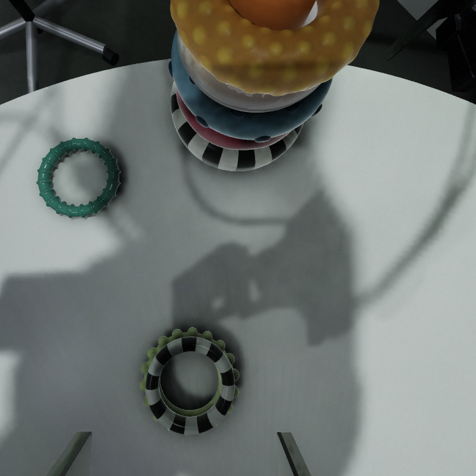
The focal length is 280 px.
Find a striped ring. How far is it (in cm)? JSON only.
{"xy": [203, 421], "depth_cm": 18.0}
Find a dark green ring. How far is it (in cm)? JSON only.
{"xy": [47, 167], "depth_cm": 21.0}
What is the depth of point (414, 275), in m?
0.21
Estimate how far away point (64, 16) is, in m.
1.35
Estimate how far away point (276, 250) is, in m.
0.21
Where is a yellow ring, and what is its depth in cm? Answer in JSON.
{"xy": [332, 29], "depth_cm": 10.5}
